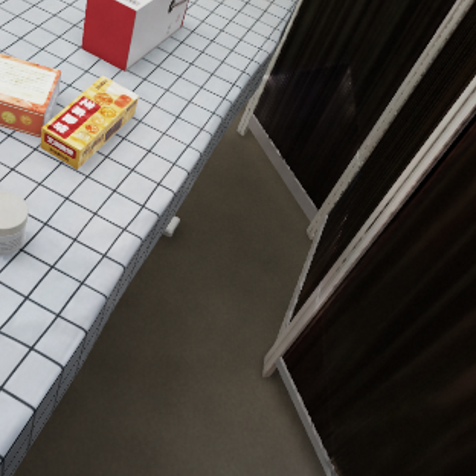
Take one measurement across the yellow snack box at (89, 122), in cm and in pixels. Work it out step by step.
Physical size ≈ 6.7 cm
Edge pixels: (71, 102), (107, 140)
Size in pixels = √((107 - 71)² + (140 - 102)²) = 52 px
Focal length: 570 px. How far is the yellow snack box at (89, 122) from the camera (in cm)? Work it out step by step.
Distance = focal length · physical size / size in pixels = 570 · 6.7 / 52 = 73.4 cm
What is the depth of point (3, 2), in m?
0.923
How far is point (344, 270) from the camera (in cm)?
111.9
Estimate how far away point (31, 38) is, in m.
0.877
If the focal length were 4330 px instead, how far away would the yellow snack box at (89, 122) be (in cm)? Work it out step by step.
Distance = focal length · physical size / size in pixels = 4330 · 6.7 / 52 = 557.9 cm
